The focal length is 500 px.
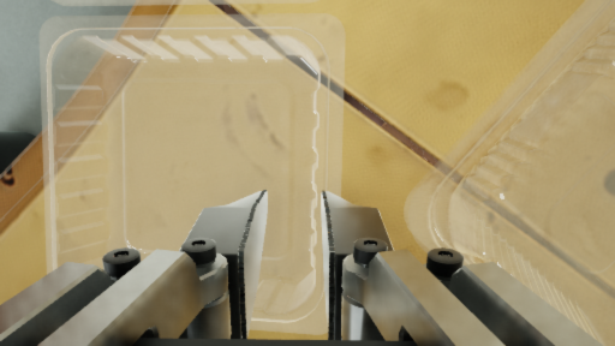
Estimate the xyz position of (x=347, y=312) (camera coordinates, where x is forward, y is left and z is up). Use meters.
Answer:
(0.092, -0.007, -0.026)

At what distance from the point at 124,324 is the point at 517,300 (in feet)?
0.168

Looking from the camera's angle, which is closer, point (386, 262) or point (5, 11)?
point (386, 262)

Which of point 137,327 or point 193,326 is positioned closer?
point 137,327

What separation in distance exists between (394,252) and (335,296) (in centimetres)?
2.6

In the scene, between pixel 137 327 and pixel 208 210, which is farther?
pixel 208 210

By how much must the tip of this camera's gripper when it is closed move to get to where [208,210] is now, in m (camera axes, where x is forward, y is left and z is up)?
(-0.038, 0.020, -0.001)

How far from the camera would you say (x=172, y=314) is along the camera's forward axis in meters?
0.076

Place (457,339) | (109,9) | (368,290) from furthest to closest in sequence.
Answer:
1. (109,9)
2. (368,290)
3. (457,339)

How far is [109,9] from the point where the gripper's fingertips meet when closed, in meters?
0.647

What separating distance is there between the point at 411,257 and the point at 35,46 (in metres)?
0.783

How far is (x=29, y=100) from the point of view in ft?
2.381

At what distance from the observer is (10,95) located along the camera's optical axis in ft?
2.393

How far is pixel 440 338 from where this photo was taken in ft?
0.196

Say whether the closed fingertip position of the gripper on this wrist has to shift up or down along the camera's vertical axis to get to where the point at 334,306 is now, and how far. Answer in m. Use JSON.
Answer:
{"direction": "down", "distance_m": 0.019}

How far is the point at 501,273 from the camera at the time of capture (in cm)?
7.3

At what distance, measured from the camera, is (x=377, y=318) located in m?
0.081

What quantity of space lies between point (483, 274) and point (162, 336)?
4.8 centimetres

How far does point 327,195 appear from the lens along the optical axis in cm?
14.6

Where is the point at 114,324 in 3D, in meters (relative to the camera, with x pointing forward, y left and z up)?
(0.061, 0.024, -0.019)

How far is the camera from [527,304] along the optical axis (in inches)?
2.56

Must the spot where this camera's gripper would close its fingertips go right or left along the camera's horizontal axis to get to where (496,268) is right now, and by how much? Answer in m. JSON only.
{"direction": "right", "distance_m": 0.033}

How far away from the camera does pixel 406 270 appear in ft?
0.242

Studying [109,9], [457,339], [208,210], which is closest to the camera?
[457,339]

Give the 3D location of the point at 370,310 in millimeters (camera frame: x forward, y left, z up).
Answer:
(84, -11, -23)
